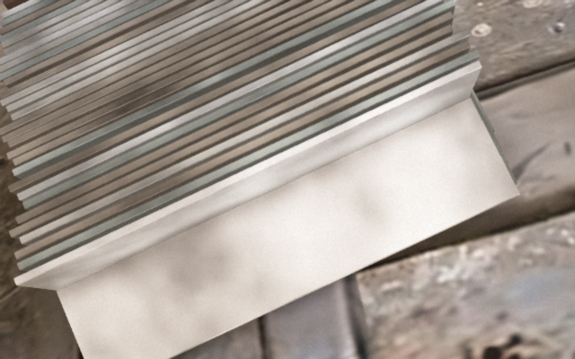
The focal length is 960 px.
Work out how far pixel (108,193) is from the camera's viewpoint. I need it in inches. 13.7
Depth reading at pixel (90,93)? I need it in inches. 15.5
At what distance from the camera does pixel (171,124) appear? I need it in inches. 14.2
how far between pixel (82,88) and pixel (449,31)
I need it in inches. 6.0
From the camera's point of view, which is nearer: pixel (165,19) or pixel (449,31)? pixel (449,31)
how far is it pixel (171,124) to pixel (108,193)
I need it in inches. 1.4
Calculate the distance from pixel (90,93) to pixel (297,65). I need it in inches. 3.6
